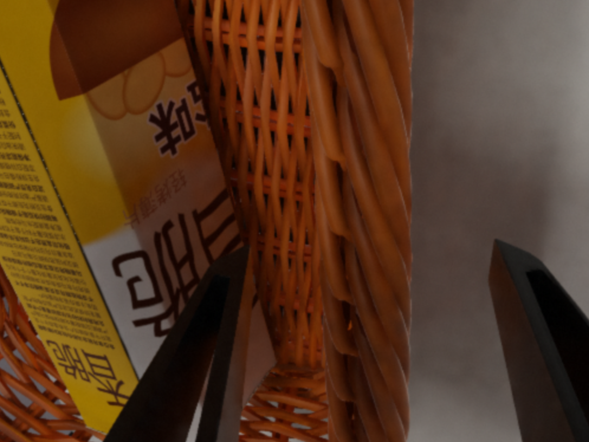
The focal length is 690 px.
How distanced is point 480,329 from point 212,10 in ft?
0.419

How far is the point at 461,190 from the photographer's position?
0.647 feet

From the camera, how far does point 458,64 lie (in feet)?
0.584

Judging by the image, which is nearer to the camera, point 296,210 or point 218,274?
point 218,274

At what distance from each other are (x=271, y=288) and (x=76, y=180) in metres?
0.092

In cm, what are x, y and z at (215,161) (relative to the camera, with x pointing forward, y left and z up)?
(20.3, 2.3, 1.8)

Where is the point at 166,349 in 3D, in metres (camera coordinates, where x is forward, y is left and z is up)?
(0.096, 0.018, -0.018)

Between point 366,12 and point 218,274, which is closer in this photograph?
point 366,12

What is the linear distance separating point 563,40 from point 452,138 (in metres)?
0.040

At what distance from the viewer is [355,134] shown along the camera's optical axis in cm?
9.9

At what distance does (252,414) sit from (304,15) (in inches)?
7.25

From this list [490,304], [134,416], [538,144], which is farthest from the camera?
[490,304]

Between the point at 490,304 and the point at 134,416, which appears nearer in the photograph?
the point at 134,416

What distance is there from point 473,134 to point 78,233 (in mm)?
107

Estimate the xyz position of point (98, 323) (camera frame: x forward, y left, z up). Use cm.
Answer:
(19.3, 5.4, -2.8)

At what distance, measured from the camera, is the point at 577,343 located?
100mm

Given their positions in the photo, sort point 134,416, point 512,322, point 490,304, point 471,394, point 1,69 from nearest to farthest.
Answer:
point 134,416 < point 512,322 < point 1,69 < point 490,304 < point 471,394

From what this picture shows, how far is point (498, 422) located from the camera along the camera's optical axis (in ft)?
0.780

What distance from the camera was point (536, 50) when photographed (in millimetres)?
167

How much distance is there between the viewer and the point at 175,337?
3.87 inches

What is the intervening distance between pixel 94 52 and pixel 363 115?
90 mm

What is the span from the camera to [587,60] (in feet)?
0.532

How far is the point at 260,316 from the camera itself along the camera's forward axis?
233 mm
